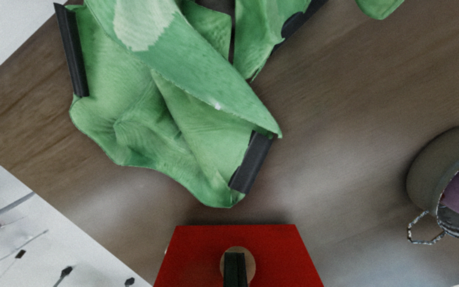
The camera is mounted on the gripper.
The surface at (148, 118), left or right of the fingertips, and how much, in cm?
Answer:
5.4 to the left
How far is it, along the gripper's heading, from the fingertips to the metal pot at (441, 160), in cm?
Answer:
3.0
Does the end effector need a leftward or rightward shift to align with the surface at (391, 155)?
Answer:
right
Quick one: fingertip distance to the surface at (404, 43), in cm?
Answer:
18.2
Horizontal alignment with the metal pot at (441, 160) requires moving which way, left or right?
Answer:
right
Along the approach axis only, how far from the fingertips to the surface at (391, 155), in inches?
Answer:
1.9
